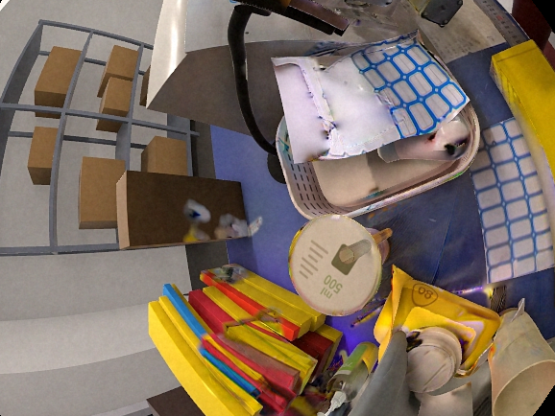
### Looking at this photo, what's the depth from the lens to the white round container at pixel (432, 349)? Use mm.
182 mm

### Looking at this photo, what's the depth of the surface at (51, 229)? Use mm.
901 mm

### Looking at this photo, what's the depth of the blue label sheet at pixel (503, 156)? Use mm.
189 mm

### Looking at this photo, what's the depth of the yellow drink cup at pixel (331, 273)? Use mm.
208 mm

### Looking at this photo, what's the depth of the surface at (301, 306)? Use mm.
348 mm

